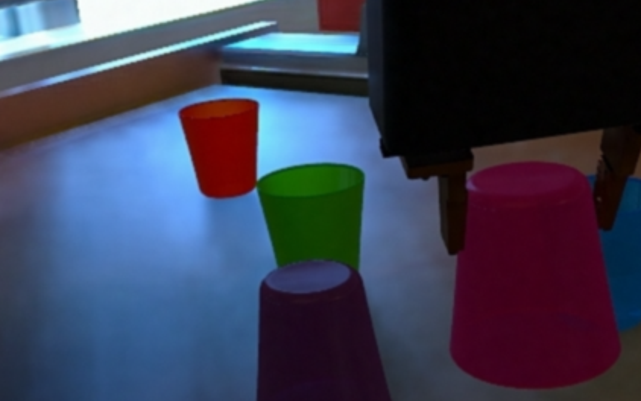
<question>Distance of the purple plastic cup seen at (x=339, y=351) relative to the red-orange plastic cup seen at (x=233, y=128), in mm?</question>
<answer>446 millimeters.</answer>
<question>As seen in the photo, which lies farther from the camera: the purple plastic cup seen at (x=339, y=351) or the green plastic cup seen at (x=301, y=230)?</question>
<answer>The green plastic cup.</answer>
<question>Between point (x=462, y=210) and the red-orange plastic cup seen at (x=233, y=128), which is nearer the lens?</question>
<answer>Point (x=462, y=210).</answer>
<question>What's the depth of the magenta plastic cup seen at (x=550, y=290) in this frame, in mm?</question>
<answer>442 millimeters.</answer>
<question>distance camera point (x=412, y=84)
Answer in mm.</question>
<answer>374 millimeters.</answer>
